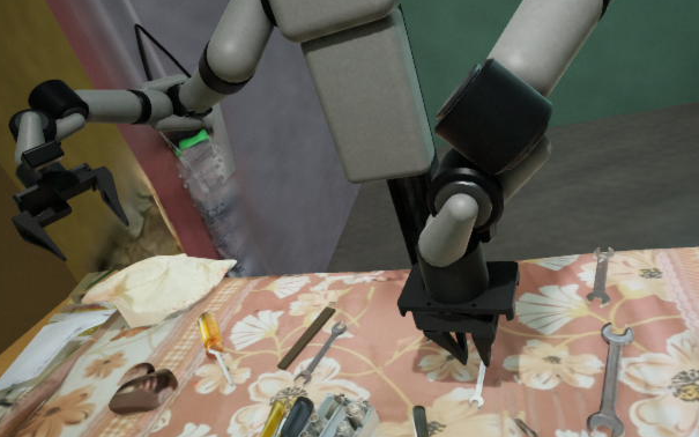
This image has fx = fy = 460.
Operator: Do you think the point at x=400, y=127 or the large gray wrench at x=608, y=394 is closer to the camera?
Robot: large gray wrench at x=608, y=394
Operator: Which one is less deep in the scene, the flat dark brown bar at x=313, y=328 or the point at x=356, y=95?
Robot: flat dark brown bar at x=313, y=328
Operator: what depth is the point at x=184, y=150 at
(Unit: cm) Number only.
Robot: 130.3
